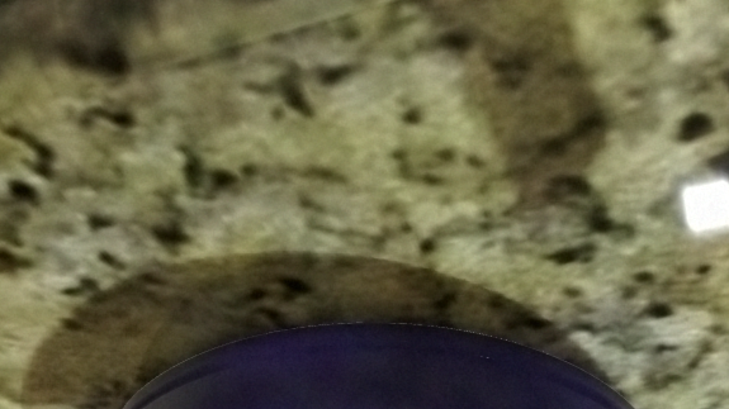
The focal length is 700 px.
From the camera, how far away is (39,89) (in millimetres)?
92

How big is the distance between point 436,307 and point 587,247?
26 mm

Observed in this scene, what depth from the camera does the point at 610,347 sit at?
0.382 feet

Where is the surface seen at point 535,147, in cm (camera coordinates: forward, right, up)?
(9.0, 2.3, 0.8)

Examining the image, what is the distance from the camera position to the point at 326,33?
0.08 m

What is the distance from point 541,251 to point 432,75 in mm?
35

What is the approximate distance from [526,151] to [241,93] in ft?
0.12

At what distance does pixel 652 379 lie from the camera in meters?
0.12

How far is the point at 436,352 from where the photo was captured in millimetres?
113

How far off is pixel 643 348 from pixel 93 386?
0.10 m

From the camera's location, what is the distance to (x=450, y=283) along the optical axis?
10.9 centimetres

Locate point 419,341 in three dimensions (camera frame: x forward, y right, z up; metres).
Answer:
(0.113, 0.009, -0.022)

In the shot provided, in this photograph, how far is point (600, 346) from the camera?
11.7cm

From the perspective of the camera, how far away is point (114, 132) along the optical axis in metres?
0.10

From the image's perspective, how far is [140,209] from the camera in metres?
0.10

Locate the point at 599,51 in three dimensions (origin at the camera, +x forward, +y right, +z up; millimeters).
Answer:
(80, 28, 18)

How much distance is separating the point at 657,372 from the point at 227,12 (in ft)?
0.31

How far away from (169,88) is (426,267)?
4.5 centimetres
